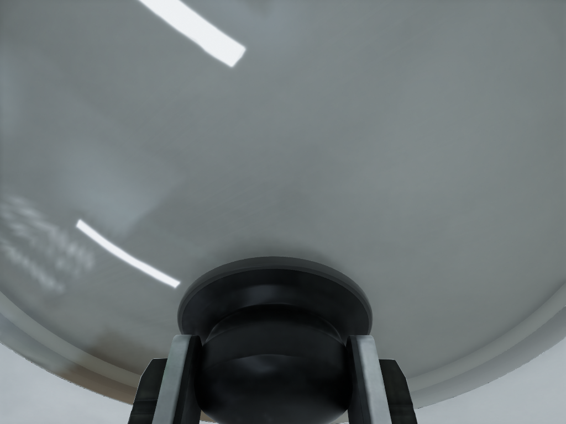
Q: How big is the depth gap between the point at (539, 422) and the point at (303, 405) (cm)? Format: JSON
A: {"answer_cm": 14.5}
Q: Camera distance of the point at (286, 399) (cm)? Format: JSON
A: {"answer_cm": 10.1}
Q: Estimate depth: the point at (147, 382). Use cm. Format: JSON
A: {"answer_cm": 10.6}
Q: What's the z-distance of the point at (210, 296) from the camera (cm)? Format: JSON
A: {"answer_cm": 11.5}
Q: Report the point-to-point distance between the point at (108, 423) and the point at (286, 399). Use cm. Format: JSON
A: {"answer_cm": 21.1}
Q: I'd like the distance from the camera to the point at (58, 383). Use cm. Format: JSON
A: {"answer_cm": 22.7}
